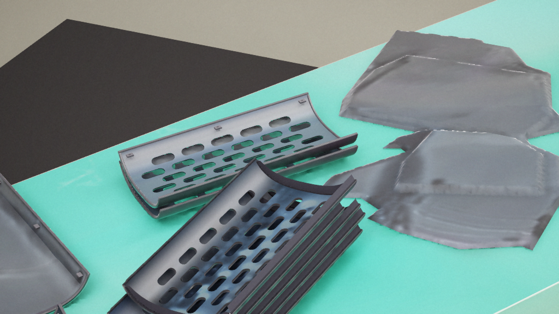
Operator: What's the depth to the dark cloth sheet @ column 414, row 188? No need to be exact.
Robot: approx. 126 cm
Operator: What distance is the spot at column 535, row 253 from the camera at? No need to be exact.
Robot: approx. 118 cm
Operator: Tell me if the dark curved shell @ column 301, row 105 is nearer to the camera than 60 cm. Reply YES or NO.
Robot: NO
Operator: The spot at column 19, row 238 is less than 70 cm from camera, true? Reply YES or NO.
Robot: NO
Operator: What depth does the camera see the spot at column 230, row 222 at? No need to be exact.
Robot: approx. 115 cm
